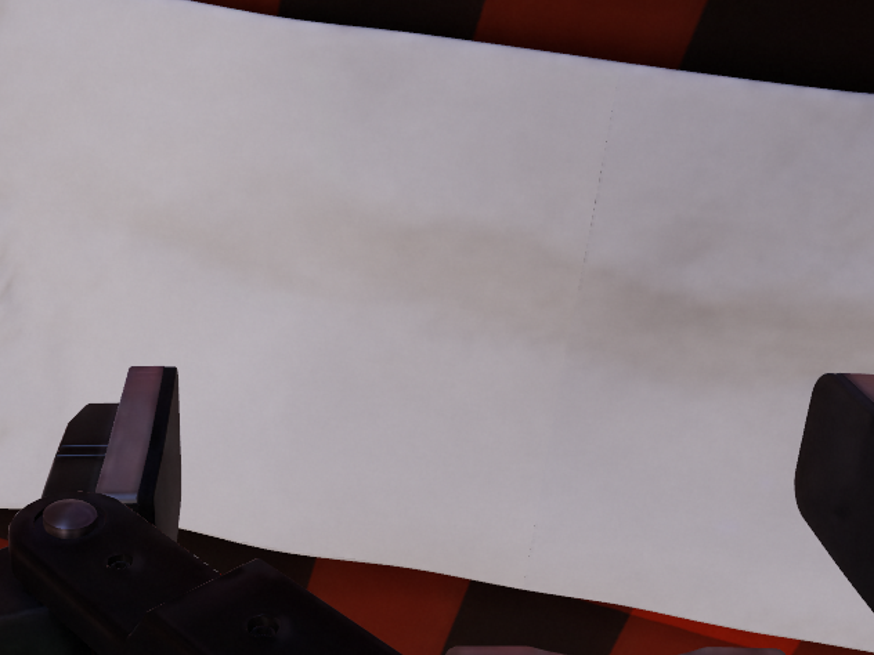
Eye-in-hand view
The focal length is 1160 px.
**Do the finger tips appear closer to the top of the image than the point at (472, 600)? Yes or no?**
yes

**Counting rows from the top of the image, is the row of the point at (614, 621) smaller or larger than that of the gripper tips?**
larger

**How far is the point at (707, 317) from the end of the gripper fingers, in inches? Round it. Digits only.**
4

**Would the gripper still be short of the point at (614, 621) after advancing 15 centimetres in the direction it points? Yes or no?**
no

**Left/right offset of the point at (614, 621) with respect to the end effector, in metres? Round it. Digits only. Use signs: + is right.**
0.06

